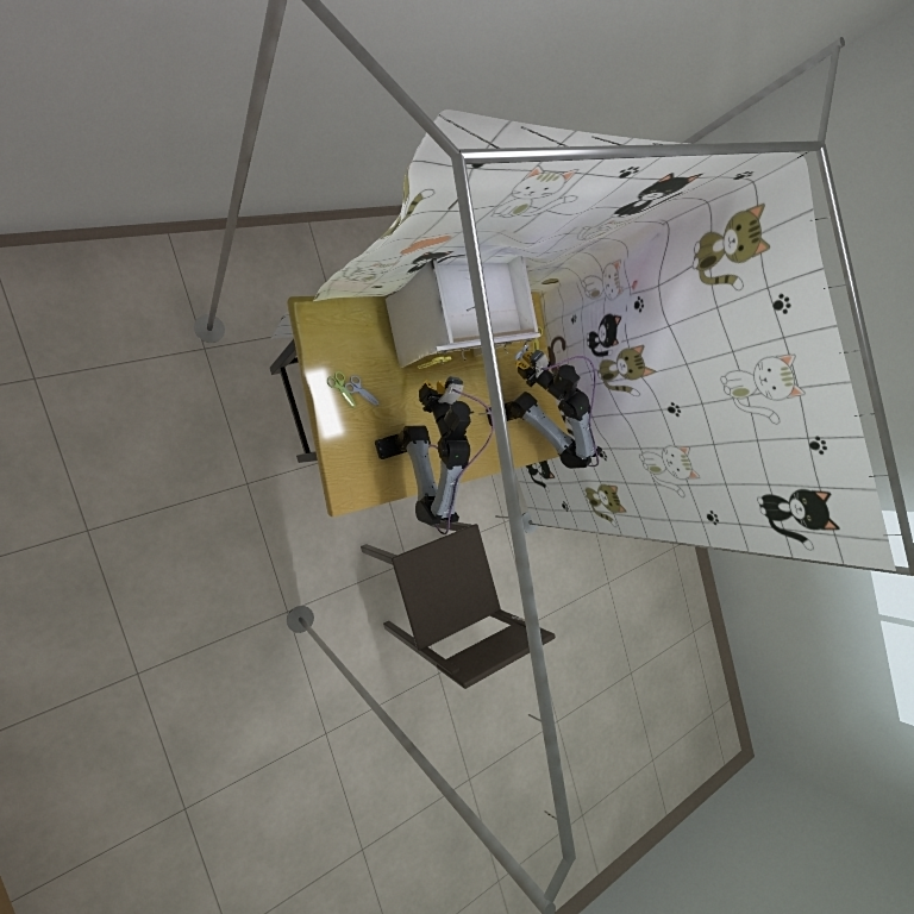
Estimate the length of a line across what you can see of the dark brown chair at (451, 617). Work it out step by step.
Real span ≈ 58.1 cm
Opposite edges: (417, 547), (481, 680)
Span in pixels = √((481 − 417)² + (680 − 547)²) = 148 px
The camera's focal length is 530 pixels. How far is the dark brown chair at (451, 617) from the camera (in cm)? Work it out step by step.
Distance from the camera = focal length × real span / span in pixels = 530 × 58.1 / 148 = 208.1 cm
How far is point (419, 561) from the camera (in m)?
2.21
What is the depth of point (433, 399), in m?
1.54
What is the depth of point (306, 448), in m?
2.27
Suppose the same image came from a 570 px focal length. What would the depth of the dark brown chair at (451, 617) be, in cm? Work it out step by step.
Distance from the camera = focal length × real span / span in pixels = 570 × 58.1 / 148 = 223.8 cm
